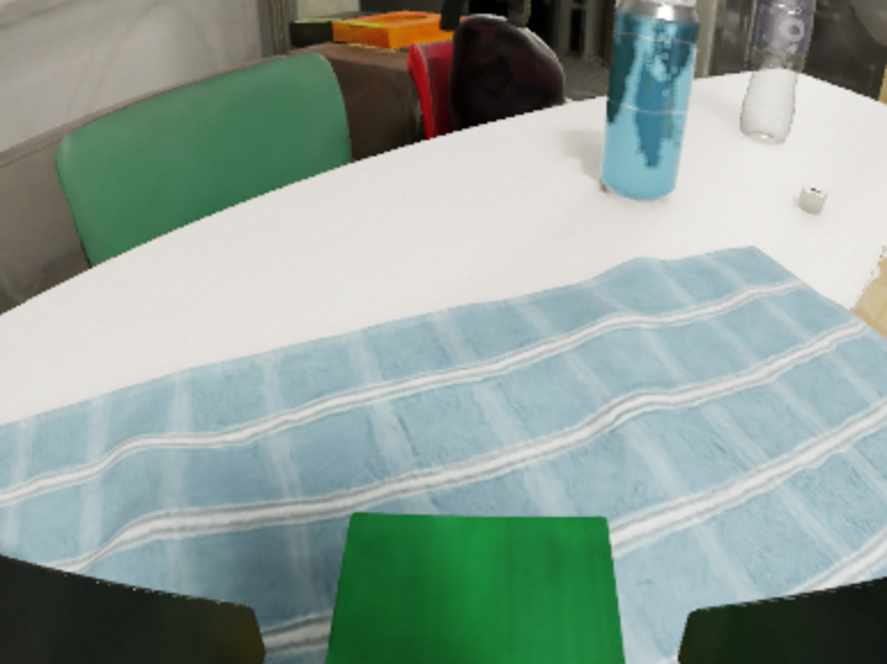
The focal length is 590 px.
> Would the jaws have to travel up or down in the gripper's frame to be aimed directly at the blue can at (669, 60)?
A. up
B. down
A.
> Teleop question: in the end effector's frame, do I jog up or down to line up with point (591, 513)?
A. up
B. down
B.
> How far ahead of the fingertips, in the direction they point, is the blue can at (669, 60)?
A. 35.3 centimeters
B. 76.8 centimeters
A.
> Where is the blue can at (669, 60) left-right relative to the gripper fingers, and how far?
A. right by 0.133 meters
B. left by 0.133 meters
A.
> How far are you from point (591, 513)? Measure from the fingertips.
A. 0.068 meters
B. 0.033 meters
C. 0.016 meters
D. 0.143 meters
D.
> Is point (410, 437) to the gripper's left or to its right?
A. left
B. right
A.
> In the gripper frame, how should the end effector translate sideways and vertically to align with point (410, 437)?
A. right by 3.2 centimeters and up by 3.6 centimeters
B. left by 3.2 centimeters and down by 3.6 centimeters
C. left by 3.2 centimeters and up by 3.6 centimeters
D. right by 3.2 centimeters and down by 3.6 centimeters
B.
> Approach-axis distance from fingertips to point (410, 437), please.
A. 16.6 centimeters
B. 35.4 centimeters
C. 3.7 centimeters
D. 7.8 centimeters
A.
